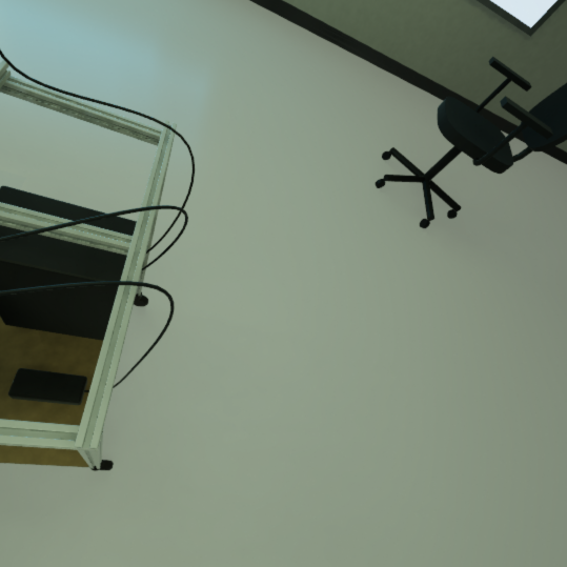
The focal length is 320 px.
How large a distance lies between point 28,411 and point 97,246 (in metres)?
0.497

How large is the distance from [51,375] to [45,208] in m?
0.359

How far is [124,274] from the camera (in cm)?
35.7

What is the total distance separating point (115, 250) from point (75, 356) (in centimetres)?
47.1

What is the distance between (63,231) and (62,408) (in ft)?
1.627

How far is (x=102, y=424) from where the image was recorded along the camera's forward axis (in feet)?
0.899

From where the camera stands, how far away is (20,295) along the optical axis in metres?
0.551

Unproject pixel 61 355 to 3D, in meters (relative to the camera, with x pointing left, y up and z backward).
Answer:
(0.557, -0.170, -0.688)

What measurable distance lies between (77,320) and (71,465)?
0.305m

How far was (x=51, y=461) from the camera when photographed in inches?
23.13

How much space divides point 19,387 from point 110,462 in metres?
0.298

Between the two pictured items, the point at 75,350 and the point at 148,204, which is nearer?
the point at 148,204

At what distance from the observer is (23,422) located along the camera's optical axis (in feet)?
0.847

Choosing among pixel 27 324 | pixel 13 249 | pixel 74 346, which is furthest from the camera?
pixel 74 346

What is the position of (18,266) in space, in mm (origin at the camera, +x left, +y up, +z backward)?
(465, 29, -479)

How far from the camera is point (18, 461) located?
561mm

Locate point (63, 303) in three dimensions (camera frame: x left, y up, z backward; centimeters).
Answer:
(46.7, -4.0, -58.5)

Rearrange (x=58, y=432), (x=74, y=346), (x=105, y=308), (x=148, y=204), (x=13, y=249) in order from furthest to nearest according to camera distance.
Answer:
1. (x=74, y=346)
2. (x=105, y=308)
3. (x=13, y=249)
4. (x=148, y=204)
5. (x=58, y=432)

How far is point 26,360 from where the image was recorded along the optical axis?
25.48 inches

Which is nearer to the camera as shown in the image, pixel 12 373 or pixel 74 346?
pixel 12 373

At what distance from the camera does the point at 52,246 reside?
516 mm

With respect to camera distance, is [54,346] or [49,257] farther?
[54,346]

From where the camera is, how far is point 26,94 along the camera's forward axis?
17.78 inches
